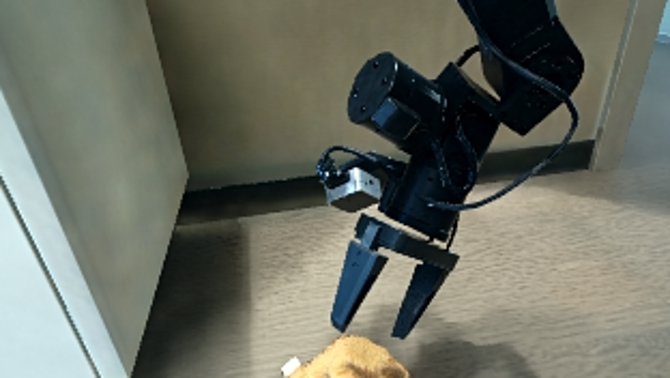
Q1. Could you estimate how far the point at (325, 215) is from the camera (metres)? Answer in a sentence.
A1. The point at (325, 215) is at a depth of 0.738 metres.

Q2. How much distance separates the camera from the point at (441, 316) (metres)? Answer in a sentence.
A2. The distance between the camera and the point at (441, 316) comes out to 0.515 metres.

Q3. Out of the point at (649, 215) and the point at (144, 18), which is closer in? Answer in a sentence.
A3. Of the point at (649, 215) and the point at (144, 18), the shallower in depth is the point at (144, 18).

